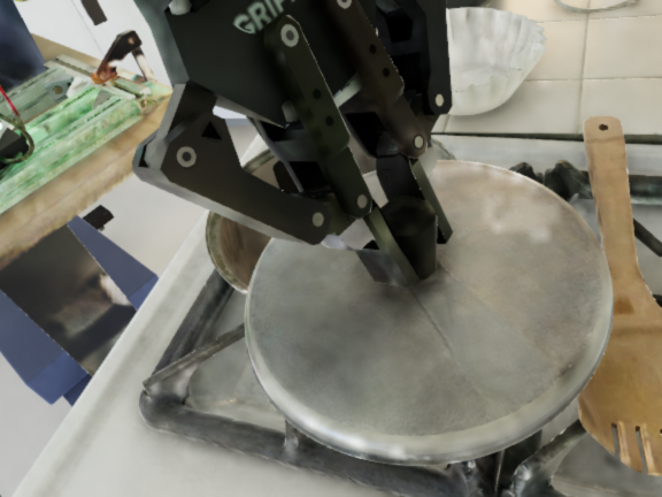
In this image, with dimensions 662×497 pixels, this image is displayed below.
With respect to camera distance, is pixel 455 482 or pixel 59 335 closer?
pixel 455 482

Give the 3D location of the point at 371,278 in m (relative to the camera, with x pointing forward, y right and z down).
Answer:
(0.238, 0.017, 0.013)

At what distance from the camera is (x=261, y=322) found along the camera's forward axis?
238 mm

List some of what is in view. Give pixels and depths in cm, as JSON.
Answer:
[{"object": "wooden utensil", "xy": [655, 376], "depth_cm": 28.2}]

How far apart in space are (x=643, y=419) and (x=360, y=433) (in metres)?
0.160

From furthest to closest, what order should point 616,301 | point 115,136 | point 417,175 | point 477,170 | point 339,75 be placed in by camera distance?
point 115,136 → point 616,301 → point 477,170 → point 417,175 → point 339,75

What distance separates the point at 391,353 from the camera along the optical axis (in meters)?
0.212

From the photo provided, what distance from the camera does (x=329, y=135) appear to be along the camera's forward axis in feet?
0.584

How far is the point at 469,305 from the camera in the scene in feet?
0.719

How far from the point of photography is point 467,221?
0.250m

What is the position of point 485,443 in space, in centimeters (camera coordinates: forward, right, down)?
(18.9, 5.2, 6.6)

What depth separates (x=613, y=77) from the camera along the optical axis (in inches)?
19.59

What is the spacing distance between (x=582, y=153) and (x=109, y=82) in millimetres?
703

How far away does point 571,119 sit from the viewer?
1.550ft

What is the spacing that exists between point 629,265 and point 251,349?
0.233 m

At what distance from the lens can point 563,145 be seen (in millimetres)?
459

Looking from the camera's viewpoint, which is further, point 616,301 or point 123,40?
point 123,40

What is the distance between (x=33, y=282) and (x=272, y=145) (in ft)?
2.231
